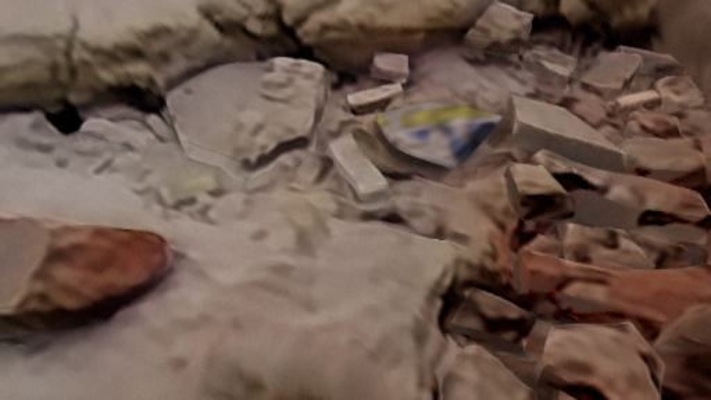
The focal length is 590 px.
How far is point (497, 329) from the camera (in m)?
0.17
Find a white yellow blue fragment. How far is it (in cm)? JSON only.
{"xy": [410, 128], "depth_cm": 26.7}
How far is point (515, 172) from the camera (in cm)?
22.8
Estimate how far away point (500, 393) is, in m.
0.15
